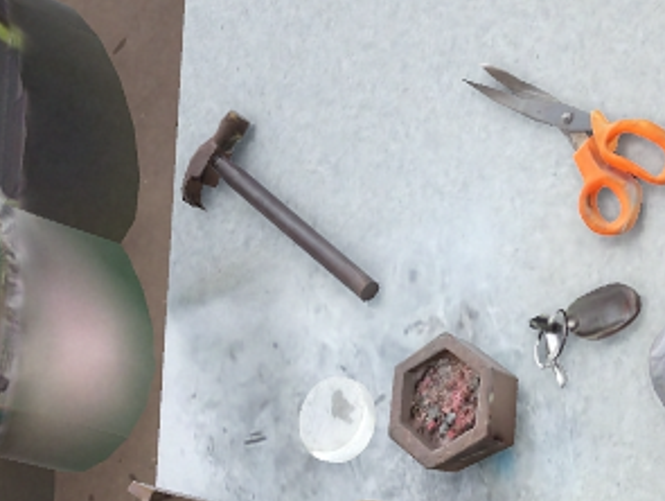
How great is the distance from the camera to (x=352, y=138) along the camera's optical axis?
2430 mm

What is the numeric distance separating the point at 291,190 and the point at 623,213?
1.191 ft

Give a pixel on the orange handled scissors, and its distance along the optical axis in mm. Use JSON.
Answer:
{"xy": [616, 179], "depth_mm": 2236}

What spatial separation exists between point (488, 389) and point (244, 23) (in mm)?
494

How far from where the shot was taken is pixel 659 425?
217.3 cm

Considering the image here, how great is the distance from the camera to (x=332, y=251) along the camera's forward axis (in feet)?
7.843

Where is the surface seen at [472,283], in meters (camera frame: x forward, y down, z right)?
(2.315, 0.028, 0.119)

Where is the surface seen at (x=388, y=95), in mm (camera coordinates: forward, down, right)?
(2416, -137, 50)

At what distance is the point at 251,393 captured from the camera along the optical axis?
95.85 inches

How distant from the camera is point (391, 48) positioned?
95.53 inches

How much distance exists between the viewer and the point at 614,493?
2184 millimetres

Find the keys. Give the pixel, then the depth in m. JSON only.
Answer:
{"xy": [600, 308], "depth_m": 2.217}

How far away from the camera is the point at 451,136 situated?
2363 mm

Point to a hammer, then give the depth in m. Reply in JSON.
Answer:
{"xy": [287, 220], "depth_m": 2.425}

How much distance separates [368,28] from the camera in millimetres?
2447
